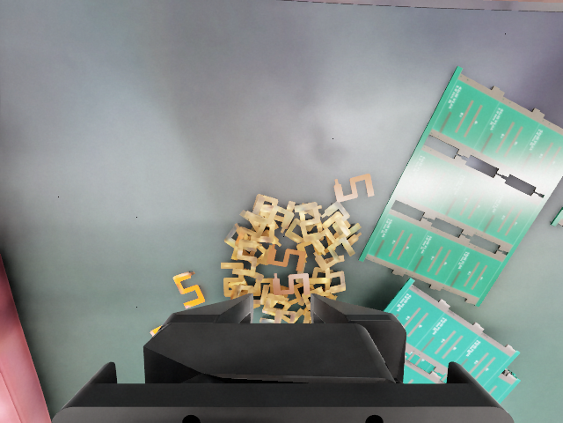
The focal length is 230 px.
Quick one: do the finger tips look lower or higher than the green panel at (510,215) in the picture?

lower

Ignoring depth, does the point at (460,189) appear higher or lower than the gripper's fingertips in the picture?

higher

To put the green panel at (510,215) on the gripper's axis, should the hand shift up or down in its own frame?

up

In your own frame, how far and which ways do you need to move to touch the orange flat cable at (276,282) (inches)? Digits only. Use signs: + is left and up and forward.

[0.2, 0.2, 0.9]

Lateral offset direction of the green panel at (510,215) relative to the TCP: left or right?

right

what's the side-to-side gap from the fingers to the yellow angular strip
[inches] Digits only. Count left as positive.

0.9

